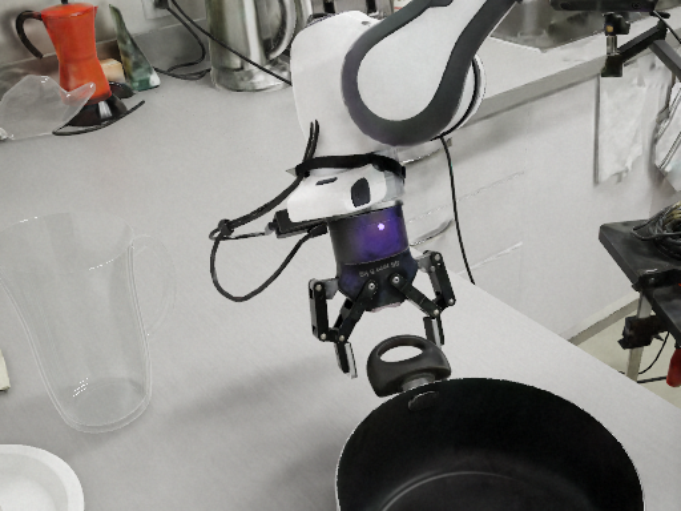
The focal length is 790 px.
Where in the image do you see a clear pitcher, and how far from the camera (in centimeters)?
[85, 354], 78.4 centimeters

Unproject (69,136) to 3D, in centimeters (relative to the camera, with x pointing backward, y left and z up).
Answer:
(-157.4, 53.8, 23.7)

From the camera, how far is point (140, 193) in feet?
4.40

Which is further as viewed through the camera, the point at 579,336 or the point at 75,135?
the point at 579,336

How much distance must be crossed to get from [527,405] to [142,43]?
139.2 cm

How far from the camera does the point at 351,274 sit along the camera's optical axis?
0.77 meters

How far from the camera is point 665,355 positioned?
2300 mm

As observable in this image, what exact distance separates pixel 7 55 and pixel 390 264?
1.24 meters

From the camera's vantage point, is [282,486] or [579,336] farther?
[579,336]

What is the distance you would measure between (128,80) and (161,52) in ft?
0.34

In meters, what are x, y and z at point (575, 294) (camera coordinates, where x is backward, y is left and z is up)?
(-2.199, -0.652, -0.109)

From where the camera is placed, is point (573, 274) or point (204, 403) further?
point (573, 274)

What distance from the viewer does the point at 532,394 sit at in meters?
0.73

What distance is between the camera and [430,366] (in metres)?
0.76

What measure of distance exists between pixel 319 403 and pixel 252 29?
1.05m

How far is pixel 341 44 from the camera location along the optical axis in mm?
716

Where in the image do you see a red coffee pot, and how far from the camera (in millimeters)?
[76,23], 1528 millimeters

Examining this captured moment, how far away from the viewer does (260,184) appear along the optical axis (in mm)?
1346

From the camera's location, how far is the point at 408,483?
76.7 centimetres
